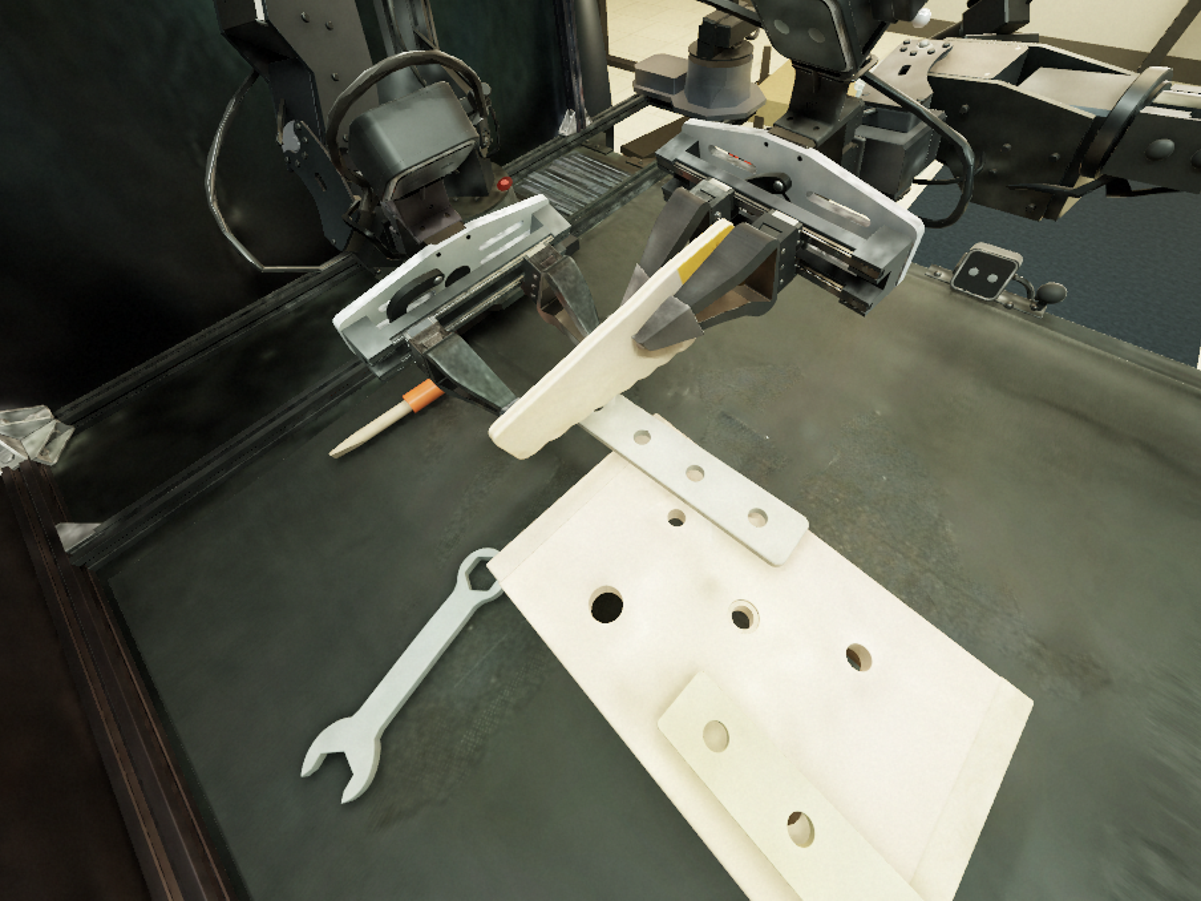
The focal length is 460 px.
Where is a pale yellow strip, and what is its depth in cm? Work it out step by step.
Pixel: (832, 857)
Opposite edges: (753, 842), (812, 784)
Size in the image = √((812 - 753)² + (842 - 784)²) = 83 px
True size ≈ 2.8 cm
Depth = focal length × true size / size in the image = 460 × 2.8 / 83 = 15.5 cm
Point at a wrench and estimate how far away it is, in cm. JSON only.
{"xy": [417, 658], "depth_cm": 30.8}
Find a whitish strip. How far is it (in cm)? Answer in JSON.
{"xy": [664, 456], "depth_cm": 25.0}
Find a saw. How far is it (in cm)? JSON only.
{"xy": [607, 368], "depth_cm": 24.0}
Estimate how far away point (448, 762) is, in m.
0.282
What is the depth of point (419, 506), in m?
0.383
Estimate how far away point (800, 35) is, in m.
0.190
